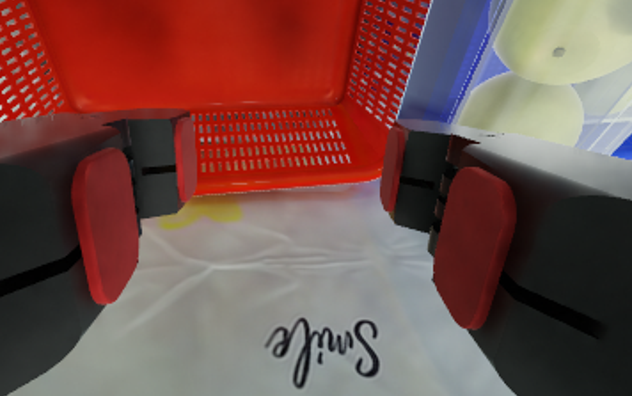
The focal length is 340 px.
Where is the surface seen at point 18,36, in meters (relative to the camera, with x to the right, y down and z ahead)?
(-0.229, -0.123, 0.249)

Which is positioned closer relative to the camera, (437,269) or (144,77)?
(437,269)

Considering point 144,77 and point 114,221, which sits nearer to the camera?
point 114,221

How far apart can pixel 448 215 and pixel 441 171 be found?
4.2cm

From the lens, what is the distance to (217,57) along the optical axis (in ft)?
1.089

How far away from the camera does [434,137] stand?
0.127m

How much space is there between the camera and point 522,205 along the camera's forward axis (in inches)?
2.55

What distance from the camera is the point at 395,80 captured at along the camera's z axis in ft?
1.030

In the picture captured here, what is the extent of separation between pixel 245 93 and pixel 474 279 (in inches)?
13.14

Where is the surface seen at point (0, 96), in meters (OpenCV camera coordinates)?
(-0.229, -0.073, 0.231)

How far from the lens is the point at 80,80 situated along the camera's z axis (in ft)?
1.013

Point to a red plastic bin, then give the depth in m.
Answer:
[162,7], 0.293 m

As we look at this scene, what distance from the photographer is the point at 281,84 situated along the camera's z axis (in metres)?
0.367

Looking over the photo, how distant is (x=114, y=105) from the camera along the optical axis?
33.1cm

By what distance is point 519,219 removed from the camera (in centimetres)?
6.5

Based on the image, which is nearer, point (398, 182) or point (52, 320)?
point (52, 320)

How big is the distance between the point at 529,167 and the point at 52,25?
1.193 feet

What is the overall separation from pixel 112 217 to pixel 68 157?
0.058ft
